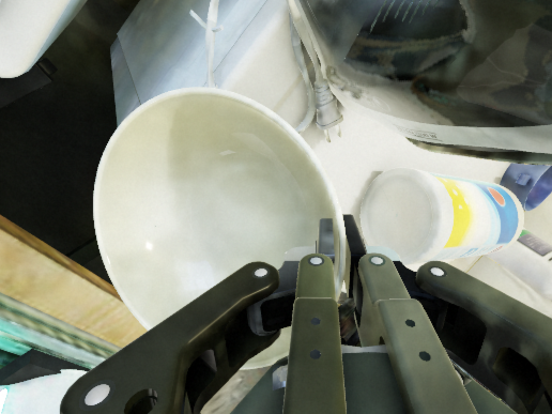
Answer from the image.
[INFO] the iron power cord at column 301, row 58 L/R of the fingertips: left
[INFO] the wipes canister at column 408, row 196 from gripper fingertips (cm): 19.7
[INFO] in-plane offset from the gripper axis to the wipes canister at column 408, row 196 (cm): 9.5 right; 5.4 down
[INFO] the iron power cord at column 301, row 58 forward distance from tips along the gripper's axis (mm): 126
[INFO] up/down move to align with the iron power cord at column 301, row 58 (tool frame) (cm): 7.9 up
